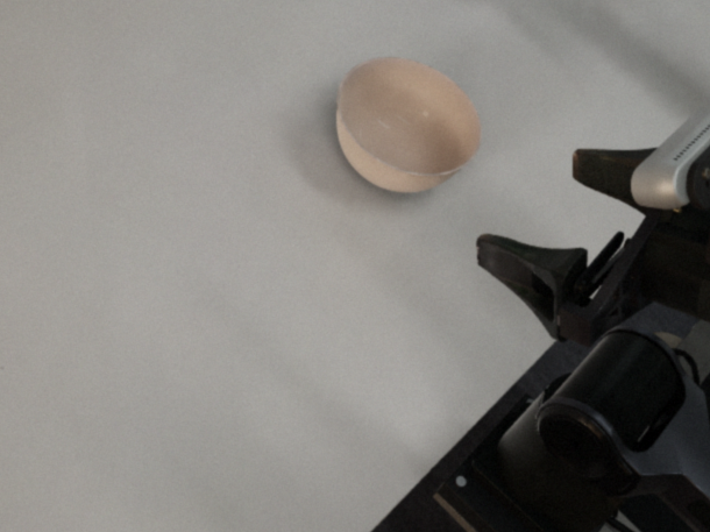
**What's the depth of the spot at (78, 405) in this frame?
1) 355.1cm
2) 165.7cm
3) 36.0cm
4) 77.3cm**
4

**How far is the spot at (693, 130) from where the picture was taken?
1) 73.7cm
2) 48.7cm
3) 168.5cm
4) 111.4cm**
2

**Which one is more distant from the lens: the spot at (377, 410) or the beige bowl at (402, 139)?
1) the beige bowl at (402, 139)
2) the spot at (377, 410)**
1

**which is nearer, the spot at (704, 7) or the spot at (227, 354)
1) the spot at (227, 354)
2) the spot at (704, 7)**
1

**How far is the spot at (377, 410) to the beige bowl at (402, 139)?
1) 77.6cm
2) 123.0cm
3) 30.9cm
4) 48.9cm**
3

